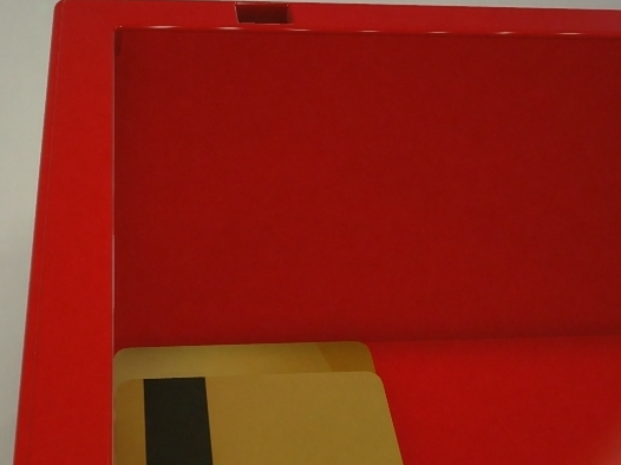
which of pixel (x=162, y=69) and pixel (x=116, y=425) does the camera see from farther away pixel (x=116, y=425)
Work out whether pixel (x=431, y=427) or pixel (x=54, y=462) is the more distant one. pixel (x=431, y=427)
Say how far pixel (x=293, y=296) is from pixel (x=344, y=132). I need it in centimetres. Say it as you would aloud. four centimetres
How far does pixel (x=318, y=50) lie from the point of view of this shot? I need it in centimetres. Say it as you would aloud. seventeen centimetres
